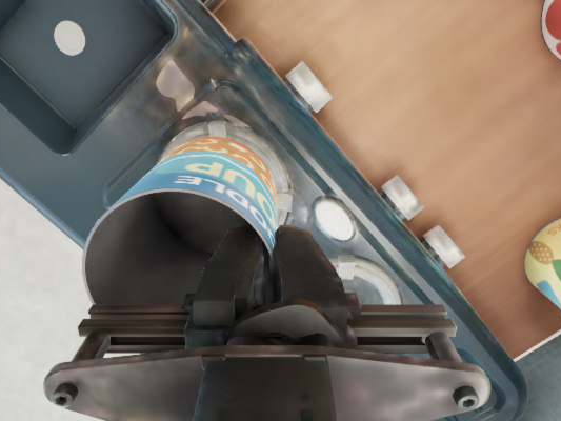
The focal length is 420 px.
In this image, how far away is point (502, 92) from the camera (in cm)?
26.4

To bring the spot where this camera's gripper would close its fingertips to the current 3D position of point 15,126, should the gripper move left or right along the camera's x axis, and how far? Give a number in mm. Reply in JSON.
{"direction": "left", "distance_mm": 144}

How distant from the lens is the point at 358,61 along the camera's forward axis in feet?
0.844

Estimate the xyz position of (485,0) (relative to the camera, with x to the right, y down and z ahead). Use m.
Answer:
(0.120, -0.122, 0.246)

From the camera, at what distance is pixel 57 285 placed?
106.4cm

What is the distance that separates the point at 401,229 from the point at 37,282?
1073 mm

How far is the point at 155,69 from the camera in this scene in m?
0.218

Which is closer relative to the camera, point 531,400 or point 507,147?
point 507,147

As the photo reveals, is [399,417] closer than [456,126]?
Yes

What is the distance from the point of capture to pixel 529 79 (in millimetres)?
262

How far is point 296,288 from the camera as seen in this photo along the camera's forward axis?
11.2 cm

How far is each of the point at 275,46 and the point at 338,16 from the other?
0.134 ft

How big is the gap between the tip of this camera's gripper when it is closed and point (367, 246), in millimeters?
113

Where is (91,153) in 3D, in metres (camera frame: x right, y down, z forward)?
(-0.107, -0.032, 0.237)

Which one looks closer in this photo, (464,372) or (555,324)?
(464,372)

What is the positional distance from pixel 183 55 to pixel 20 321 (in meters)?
1.148

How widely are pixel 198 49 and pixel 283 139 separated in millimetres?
63

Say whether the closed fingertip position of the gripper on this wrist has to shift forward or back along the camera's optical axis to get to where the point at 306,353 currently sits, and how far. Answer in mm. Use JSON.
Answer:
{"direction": "back", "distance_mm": 60}

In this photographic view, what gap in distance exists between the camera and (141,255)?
180 mm

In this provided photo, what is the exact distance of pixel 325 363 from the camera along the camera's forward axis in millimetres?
90

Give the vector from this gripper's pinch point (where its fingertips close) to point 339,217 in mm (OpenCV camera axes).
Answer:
(37, -12, 88)

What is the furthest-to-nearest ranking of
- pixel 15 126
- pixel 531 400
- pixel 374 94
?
1. pixel 531 400
2. pixel 374 94
3. pixel 15 126

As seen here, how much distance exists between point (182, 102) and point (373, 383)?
0.176m

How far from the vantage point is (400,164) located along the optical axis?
0.280 metres

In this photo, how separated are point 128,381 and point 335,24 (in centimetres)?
22.5

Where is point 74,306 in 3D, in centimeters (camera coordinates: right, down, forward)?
(-53.2, 24.8, 108.6)

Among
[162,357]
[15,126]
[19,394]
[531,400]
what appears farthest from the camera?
[19,394]
